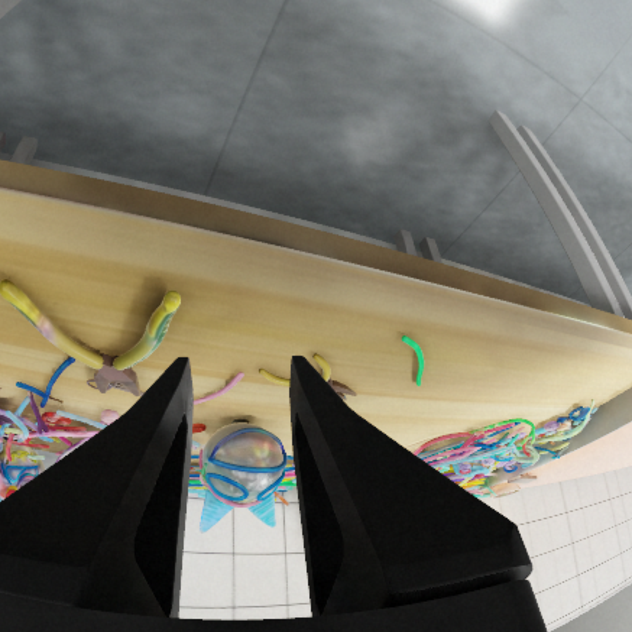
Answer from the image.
the spot at pixel (23, 551) camera depth (cm):
4.0
distance from camera to the spot at pixel (592, 287) (cm):
74.2
nearest pick (the spot at pixel (408, 236), the spot at pixel (313, 444)):
spot at pixel (313, 444)
the spot at pixel (33, 512) depth estimate (cm):
4.7
